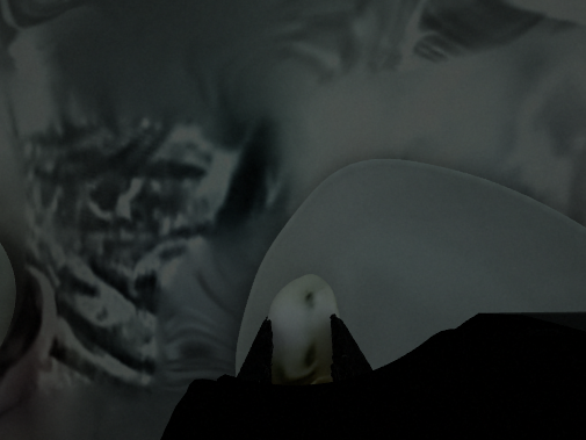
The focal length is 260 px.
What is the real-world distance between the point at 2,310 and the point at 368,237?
257mm

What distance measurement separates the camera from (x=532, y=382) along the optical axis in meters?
0.013

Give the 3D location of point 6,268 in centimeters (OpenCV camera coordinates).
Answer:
(-21.5, 3.7, 19.3)

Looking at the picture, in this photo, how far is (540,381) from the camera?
0.013 meters

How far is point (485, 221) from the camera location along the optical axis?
0.447ft

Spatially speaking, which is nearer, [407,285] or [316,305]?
[316,305]

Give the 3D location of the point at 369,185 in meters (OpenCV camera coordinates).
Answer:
(0.044, -0.020, 0.147)

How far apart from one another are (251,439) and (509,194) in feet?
0.527

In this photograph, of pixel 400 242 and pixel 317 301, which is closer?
pixel 317 301

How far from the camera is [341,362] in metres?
0.086

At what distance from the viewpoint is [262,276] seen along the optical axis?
0.150m

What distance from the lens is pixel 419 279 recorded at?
0.480 feet

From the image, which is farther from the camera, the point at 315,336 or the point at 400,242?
the point at 400,242

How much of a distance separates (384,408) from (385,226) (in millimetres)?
145

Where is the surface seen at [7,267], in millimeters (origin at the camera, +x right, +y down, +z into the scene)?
(-217, 37, 196)

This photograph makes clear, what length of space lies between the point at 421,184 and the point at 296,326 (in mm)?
101

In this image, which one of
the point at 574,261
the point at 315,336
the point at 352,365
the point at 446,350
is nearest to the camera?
the point at 446,350

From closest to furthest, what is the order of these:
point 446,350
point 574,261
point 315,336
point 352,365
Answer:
point 446,350
point 352,365
point 315,336
point 574,261

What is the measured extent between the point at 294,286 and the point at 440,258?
0.290 feet

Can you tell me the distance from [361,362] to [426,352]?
7.9cm

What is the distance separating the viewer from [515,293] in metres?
0.136

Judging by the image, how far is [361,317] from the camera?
0.150m

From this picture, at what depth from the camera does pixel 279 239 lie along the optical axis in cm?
15.0
